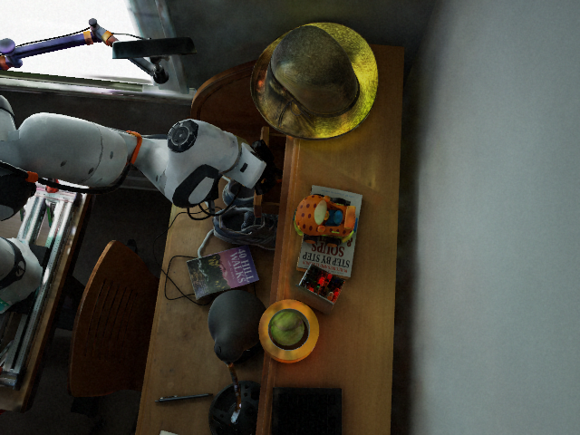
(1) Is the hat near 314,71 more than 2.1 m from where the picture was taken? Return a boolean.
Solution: false
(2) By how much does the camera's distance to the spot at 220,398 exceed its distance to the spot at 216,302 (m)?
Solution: 0.25
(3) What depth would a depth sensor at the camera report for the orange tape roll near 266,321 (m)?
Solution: 1.20
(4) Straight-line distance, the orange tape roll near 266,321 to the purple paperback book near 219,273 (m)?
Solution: 0.50
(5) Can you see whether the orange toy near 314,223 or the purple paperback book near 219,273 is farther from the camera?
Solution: purple paperback book
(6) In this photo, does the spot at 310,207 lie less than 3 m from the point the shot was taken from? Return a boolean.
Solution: true
